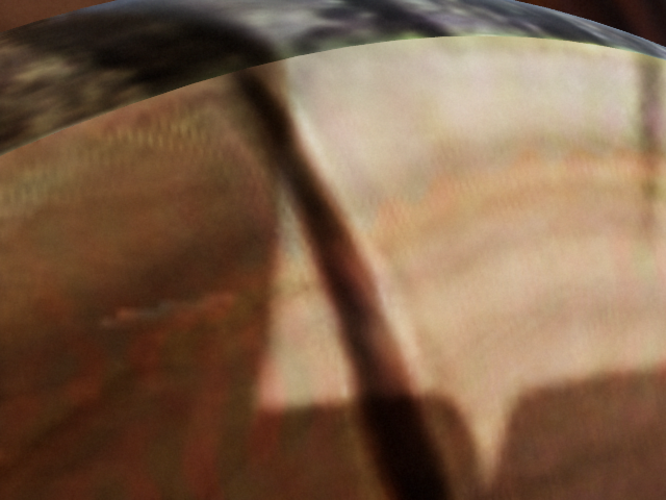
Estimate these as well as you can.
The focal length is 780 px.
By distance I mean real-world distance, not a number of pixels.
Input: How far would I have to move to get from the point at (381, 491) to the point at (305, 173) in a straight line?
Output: 3.8cm
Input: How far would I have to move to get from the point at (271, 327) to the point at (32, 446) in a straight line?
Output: 2.7cm
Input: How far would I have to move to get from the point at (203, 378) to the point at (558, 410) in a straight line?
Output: 4.9cm
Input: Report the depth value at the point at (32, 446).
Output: 7.6cm
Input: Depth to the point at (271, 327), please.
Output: 8.5cm
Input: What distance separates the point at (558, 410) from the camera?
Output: 10.3cm
